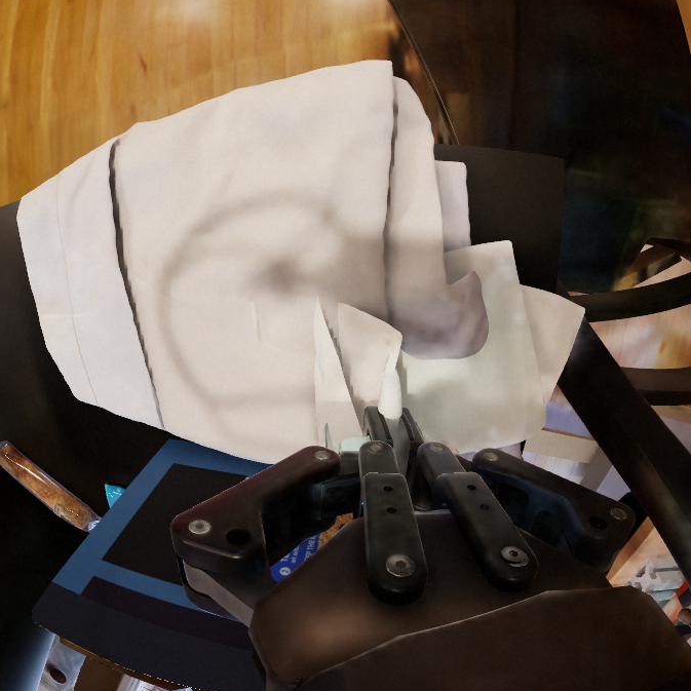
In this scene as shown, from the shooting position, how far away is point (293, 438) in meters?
0.225

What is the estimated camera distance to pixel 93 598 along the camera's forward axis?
0.417 ft

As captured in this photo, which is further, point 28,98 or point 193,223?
point 28,98

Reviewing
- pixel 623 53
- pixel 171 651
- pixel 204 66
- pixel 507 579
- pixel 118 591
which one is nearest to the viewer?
pixel 507 579

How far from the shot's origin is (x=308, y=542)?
184mm

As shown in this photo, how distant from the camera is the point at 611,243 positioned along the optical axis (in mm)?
459

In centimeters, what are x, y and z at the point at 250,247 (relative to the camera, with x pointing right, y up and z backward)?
(-4.7, 4.9, -18.6)

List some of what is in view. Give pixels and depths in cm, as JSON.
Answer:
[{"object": "white cloth", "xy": [191, 213], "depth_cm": 18.1}, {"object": "shiny wrapped snack", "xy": [43, 484], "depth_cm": 29.1}]

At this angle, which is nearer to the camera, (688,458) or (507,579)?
(507,579)

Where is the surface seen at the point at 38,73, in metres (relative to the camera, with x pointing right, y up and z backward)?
(-1.006, 0.928, -0.778)

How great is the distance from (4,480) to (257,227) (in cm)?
40.7

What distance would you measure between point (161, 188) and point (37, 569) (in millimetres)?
378

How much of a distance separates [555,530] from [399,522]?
0.225 feet

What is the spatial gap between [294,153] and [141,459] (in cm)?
25.7

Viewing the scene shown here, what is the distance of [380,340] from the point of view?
16.8 centimetres

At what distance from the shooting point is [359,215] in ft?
0.535

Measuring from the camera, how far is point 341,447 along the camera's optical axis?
13.4 centimetres

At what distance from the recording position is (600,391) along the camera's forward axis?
0.789ft
